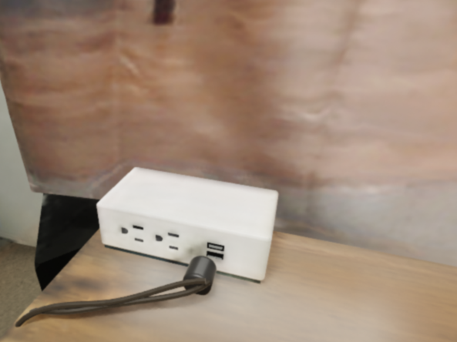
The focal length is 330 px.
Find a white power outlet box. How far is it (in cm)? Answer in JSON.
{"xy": [144, 226], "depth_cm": 25.5}
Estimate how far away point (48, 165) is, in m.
0.40
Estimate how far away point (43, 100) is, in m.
0.37
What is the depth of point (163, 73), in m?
0.33
